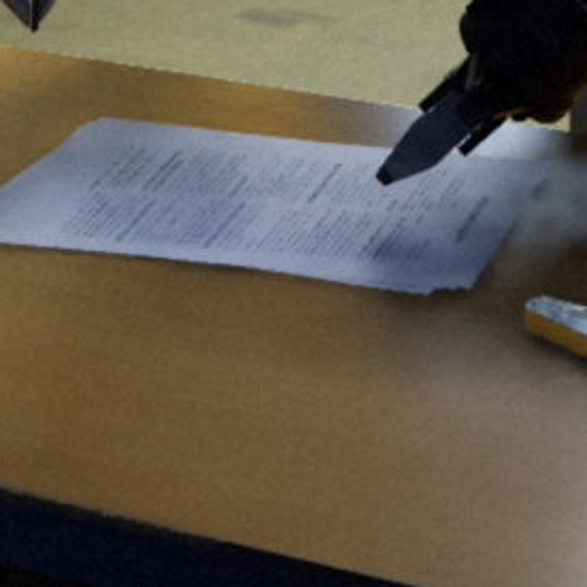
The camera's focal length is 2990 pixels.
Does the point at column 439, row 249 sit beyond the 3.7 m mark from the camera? no
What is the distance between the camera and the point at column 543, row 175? around 1.76 m
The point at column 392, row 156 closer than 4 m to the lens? yes
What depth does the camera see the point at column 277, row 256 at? around 1.65 m
